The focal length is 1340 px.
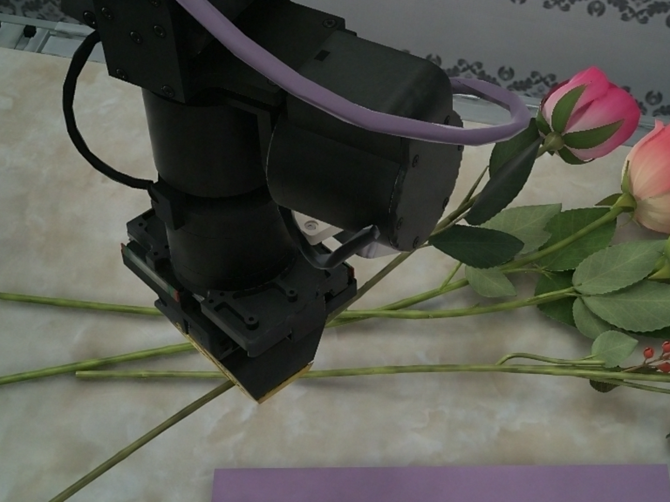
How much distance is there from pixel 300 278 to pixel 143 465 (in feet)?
0.801

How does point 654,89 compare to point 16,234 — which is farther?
point 654,89

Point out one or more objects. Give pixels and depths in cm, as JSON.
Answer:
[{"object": "magenta rose", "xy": [586, 112], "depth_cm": 77.0}]

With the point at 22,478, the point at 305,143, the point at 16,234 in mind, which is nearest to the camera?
the point at 305,143

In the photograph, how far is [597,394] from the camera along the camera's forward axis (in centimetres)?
82.6

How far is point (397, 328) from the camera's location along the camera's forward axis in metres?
0.857

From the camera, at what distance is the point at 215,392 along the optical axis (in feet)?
2.134

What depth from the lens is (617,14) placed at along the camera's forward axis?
1.020 meters

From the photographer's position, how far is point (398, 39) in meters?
1.084

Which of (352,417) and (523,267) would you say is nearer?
(352,417)

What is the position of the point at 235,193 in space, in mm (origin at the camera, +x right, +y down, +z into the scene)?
(-40, -23, 541)

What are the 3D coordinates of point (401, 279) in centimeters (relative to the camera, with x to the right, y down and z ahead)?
(4.4, 1.9, 88.5)

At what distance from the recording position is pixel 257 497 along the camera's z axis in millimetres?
766

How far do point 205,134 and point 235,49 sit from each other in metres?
0.098

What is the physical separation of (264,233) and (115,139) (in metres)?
0.431

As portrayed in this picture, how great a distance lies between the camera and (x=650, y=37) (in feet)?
3.375

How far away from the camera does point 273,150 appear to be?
50.2 centimetres

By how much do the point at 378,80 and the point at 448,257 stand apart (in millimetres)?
427
